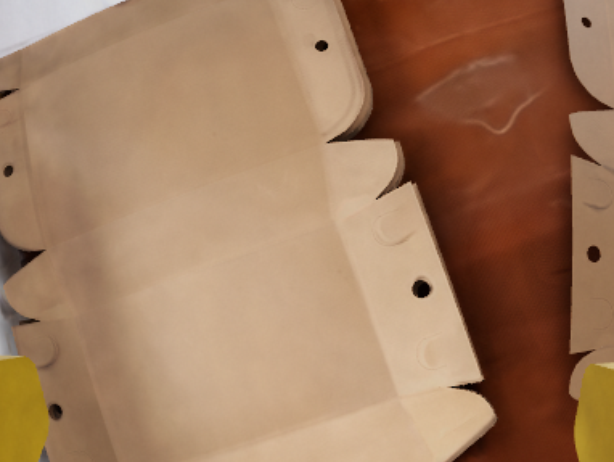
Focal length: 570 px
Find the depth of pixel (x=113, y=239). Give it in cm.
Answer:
Pixel (x=113, y=239) sits about 34.7 cm away.
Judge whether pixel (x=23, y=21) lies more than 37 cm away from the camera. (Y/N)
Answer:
Y
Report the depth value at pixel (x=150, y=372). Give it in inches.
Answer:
Somewhere near 13.0 in.
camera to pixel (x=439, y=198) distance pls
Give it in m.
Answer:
It's 0.344 m away.
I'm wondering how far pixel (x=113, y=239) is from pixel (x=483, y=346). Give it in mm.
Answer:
I get 238 mm.
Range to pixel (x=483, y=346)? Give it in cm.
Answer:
It's roughly 32.4 cm from the lens.
